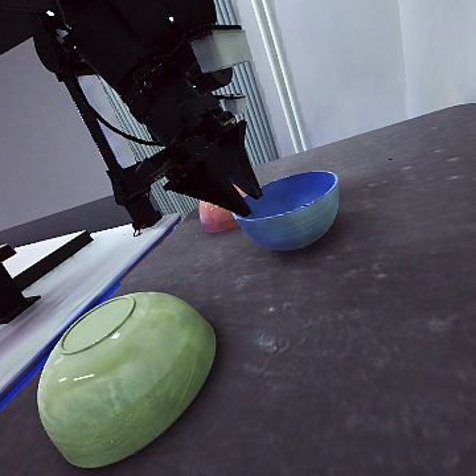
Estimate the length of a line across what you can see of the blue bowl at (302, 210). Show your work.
Real span ≈ 12.3 cm
Opposite edges: (243, 229), (338, 197)
Span in pixels = sqrt((338 - 243)^2 + (229 - 197)^2) = 100 px
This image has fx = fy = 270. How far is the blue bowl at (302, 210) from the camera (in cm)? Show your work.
Depth = focal length * real span / span in pixels = 270 * 12.3 / 100 = 33.2 cm
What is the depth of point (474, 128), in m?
0.561
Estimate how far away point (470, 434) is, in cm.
14.7
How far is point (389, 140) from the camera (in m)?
0.685
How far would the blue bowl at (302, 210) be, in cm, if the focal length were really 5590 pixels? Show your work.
Depth = focal length * real span / span in pixels = 5590 * 12.3 / 100 = 687.6 cm
